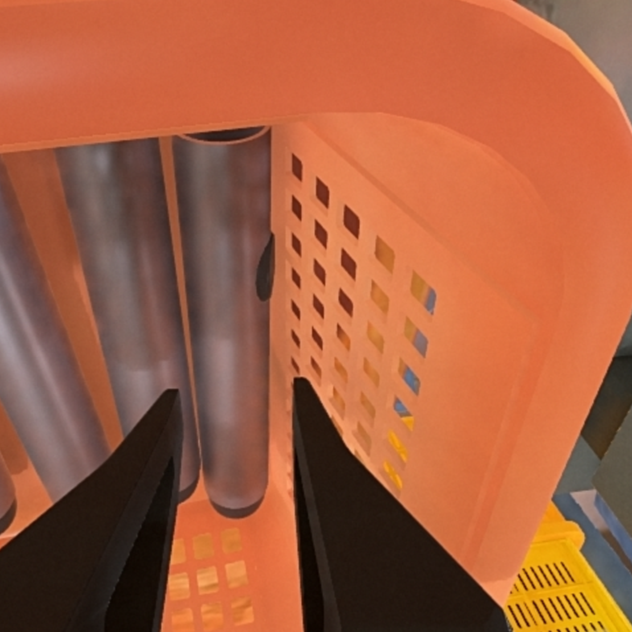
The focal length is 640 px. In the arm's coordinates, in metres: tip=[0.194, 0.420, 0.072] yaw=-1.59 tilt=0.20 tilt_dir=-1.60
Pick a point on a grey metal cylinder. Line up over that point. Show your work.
Grey metal cylinder: at (234, 343)
Spot straight below the gripper: (222, 335)
Gap right in the image ≈ 0.003 m
Gap up in the image ≈ -0.003 m
Image right, in the arm's axes = (cos(yaw), sin(yaw)) = (cos(-1.59), sin(-1.59)) = (-0.019, -1.000)
Image up, in the arm's axes = (-sin(yaw), cos(yaw)) = (1.000, -0.019)
Move = gap right × image right + gap up × image up = 0.003 × (-0.019, -1.000) + (-0.003) × (1.000, -0.019) = (-0.003, -0.003) m
Target = tip + move = (0.194, 0.420) + (-0.003, -0.003) = (0.191, 0.417) m
Length of the move = √((-0.003)² + (-0.003)²) = 0.004 m
Lined up to begin with (within 0.02 m)? 0.004 < 0.02, so yes
